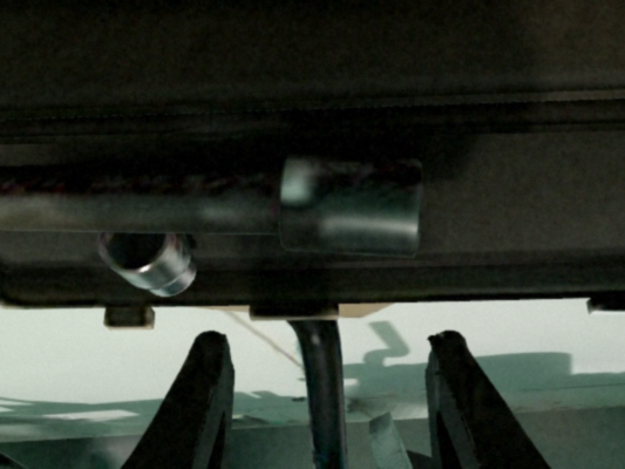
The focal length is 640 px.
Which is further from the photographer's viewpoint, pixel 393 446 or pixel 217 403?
pixel 393 446

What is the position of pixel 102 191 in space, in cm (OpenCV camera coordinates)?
(-5.8, -1.2, 17.6)

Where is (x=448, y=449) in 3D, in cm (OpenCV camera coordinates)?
(2.4, 3.7, 11.0)

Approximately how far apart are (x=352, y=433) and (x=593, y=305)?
0.664 metres

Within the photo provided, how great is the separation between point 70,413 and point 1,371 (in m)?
0.239

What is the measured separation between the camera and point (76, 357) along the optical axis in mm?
514

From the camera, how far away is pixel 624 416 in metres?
0.788

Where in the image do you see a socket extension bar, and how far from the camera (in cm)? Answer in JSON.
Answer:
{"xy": [328, 212], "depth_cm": 16.5}

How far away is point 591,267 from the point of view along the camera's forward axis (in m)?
0.265

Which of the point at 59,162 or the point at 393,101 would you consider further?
the point at 59,162

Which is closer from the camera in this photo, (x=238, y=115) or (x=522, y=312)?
(x=238, y=115)

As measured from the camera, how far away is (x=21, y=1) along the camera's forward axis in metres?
0.143

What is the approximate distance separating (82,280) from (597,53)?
0.217 metres

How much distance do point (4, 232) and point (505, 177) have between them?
17.6 cm

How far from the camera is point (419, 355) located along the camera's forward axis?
0.528 metres

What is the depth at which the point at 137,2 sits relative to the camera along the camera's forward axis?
142mm

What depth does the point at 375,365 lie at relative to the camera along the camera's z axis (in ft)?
1.829

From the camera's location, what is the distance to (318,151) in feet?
0.583
